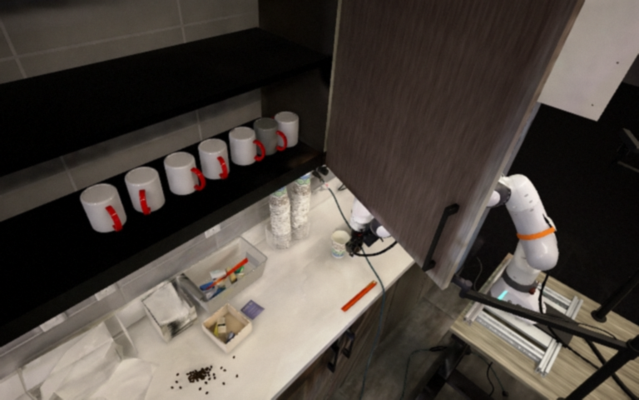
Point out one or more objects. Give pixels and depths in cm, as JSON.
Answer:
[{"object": "mug", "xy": [183, 163], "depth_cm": 104.8}, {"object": "small open box", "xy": [240, 322], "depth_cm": 151.8}, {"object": "plastic bin", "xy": [231, 256], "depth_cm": 173.3}, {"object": "napkin holder", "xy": [165, 336], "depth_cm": 141.2}]

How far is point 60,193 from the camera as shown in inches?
41.40

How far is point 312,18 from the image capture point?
1.079m

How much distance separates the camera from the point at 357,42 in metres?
0.991

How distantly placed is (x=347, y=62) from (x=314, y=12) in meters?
0.169

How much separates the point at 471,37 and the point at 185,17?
78.3 cm

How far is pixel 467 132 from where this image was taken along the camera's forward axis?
76.1cm

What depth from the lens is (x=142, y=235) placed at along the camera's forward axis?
3.164ft

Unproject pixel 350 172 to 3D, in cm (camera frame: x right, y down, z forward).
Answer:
(9.9, -8.8, 120.3)

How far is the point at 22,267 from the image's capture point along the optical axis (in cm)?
86.6

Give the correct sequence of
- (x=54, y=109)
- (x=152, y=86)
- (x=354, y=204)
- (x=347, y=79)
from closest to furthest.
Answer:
1. (x=54, y=109)
2. (x=152, y=86)
3. (x=347, y=79)
4. (x=354, y=204)

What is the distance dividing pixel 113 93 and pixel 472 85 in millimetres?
749

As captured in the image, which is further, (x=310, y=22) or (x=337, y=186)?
(x=337, y=186)

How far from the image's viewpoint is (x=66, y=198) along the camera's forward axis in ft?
3.435

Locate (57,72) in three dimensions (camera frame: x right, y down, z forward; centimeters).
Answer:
(-61.6, -30.0, 89.3)

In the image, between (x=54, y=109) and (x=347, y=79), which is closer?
(x=54, y=109)

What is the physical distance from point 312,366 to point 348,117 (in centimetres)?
101.6

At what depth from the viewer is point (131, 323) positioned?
1483 millimetres
